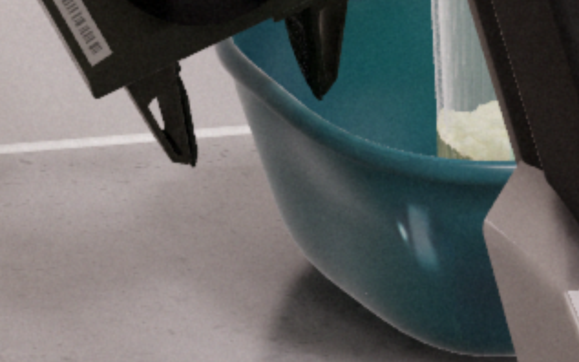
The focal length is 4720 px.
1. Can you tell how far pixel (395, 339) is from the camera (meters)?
1.53 m.
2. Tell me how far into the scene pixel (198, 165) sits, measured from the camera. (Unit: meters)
1.70 m.
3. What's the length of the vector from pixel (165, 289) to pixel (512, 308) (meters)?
0.49 m.
